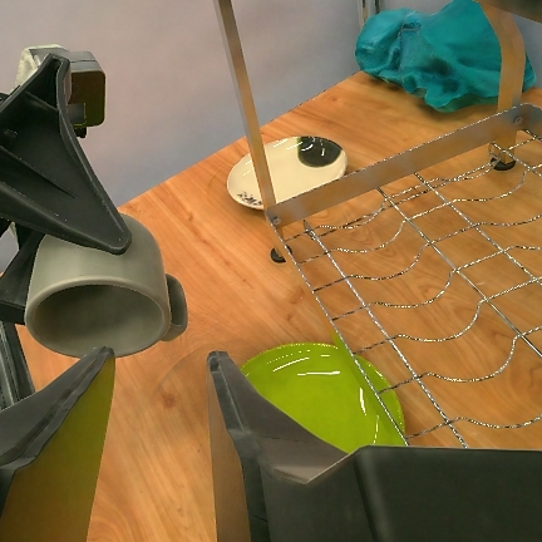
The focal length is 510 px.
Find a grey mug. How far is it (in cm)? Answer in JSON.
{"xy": [93, 314], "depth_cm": 27.2}
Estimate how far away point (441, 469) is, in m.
0.033
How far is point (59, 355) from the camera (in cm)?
56.3
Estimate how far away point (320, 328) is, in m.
0.483
